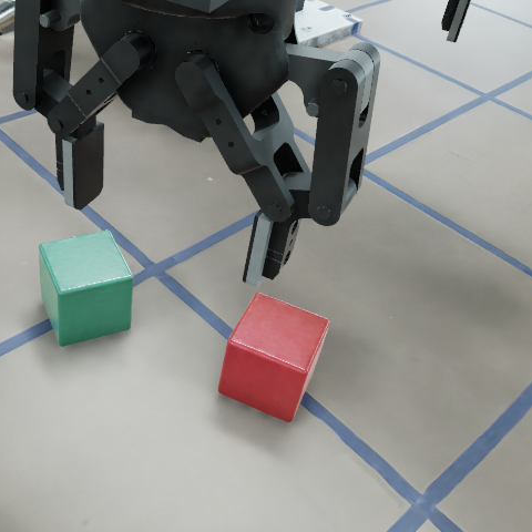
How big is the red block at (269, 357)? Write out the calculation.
Real size ≈ 6.7 cm
Opposite edges: (249, 406), (292, 304)
Size in the image = sqrt((292 - 249)^2 + (406 - 304)^2) = 111 px
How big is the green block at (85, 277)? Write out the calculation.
Real size ≈ 6.8 cm
Opposite edges: (75, 236), (100, 336)
Size in the image = sqrt((100 - 75)^2 + (336 - 236)^2) = 103 px
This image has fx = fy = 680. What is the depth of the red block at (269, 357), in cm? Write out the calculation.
Distance = focal length * real size / size in the image = 680 * 6.7 / 111 = 41.0 cm
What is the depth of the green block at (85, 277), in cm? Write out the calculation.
Distance = focal length * real size / size in the image = 680 * 6.8 / 103 = 44.9 cm
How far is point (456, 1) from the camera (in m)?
0.457
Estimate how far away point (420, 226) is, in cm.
57.0
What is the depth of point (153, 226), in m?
0.543
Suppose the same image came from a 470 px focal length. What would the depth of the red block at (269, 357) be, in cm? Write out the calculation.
Distance = focal length * real size / size in the image = 470 * 6.7 / 111 = 28.4 cm
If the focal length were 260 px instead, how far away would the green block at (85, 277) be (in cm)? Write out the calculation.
Distance = focal length * real size / size in the image = 260 * 6.8 / 103 = 17.2 cm
